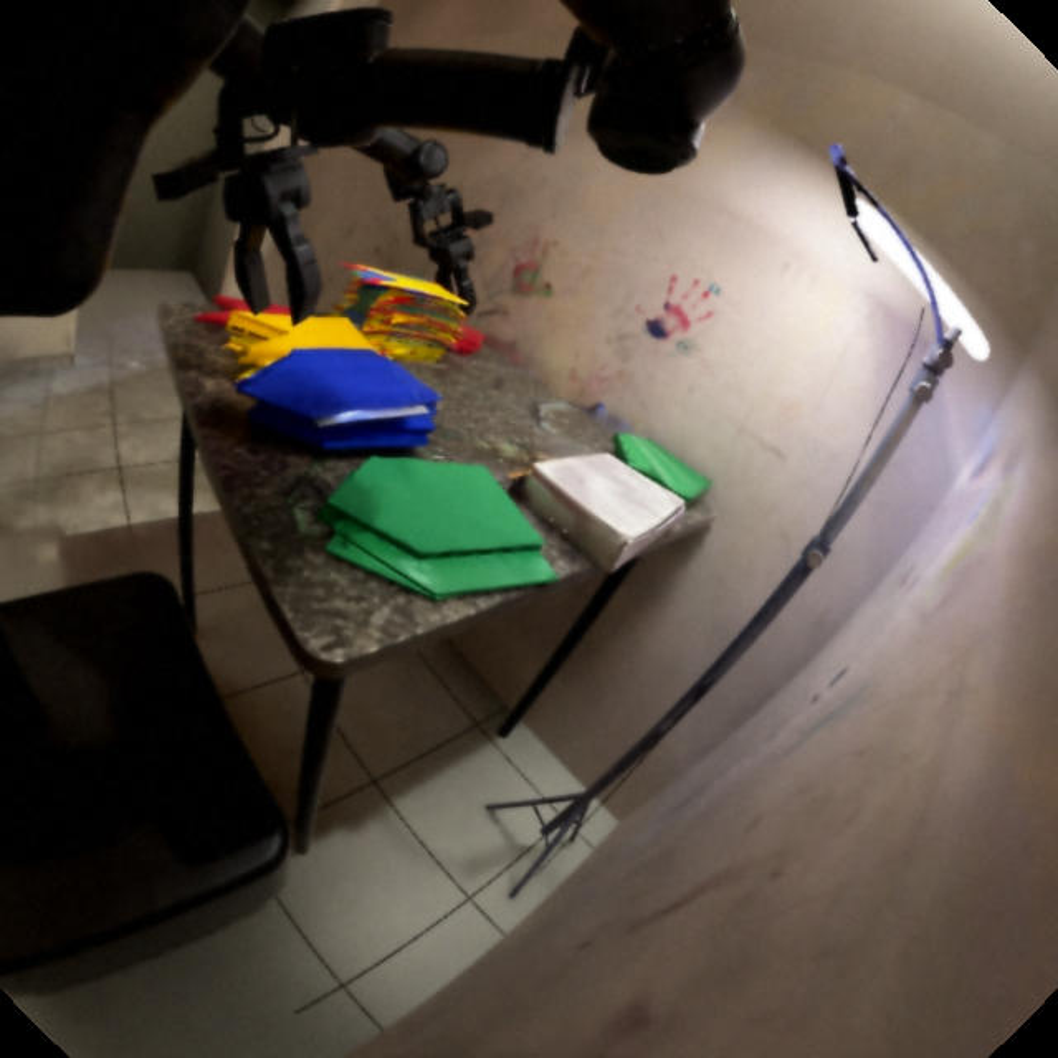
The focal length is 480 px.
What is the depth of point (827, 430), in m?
0.662
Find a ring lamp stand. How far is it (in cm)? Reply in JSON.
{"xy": [824, 539], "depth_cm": 46.8}
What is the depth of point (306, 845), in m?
0.661
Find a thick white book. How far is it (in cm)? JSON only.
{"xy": [617, 523], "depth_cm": 48.6}
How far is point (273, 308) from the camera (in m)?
0.680
